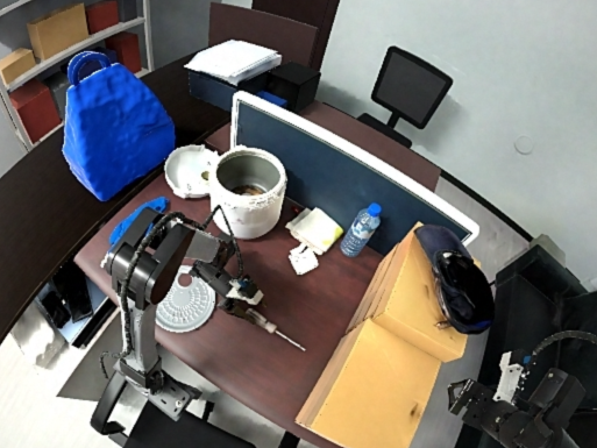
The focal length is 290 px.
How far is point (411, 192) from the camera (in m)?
0.705
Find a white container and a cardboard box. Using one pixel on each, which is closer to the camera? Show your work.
White container: at (254, 179), depth ≈ 88.4 cm
Cardboard box: at (362, 392), depth ≈ 52.5 cm
Depths: 52.5 < 88.4
Closer: cardboard box
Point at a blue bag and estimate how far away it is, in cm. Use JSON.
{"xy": [115, 150], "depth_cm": 71.4}
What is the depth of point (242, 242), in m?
0.854
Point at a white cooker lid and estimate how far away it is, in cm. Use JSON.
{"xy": [185, 162], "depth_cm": 93.0}
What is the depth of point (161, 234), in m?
0.395
